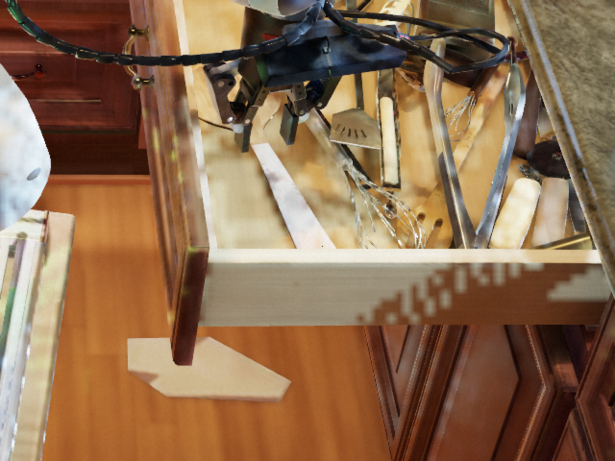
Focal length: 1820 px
1. Give the depth of the flat beige scrap near <238, 374> relative to the camera.
A. 5.6 ft B. 2.5 ft C. 3.7 ft D. 8.5 ft
D. 8.5 ft
2. distance from camera to the point at <512, 257>?
A. 1.8 ft B. 2.6 ft C. 5.4 ft D. 3.7 ft
C. 5.4 ft
3. Length of the straight line joining the metal spatula near <354, 117> and the steel whisk near <325, 141>?
A. 0.1 ft B. 0.2 ft
B. 0.2 ft
